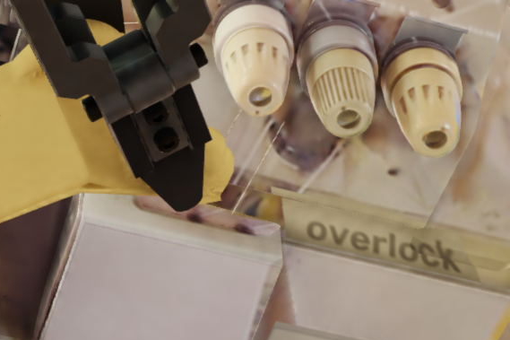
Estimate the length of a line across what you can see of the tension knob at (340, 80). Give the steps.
Physical span: about 2.5 cm
Opposite edges: (302, 87), (378, 74)
Apparent span = sqrt((378 - 302)^2 + (87 - 74)^2) = 77 px
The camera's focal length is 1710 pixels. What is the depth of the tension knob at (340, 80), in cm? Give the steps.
Distance = focal length * physical span / apparent span = 1710 * 2.5 / 77 = 55.5 cm
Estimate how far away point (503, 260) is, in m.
0.617
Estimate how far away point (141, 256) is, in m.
0.579
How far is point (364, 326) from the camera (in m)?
0.633
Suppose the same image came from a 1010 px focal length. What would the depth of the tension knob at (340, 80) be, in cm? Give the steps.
Distance = focal length * physical span / apparent span = 1010 * 2.5 / 77 = 32.8 cm
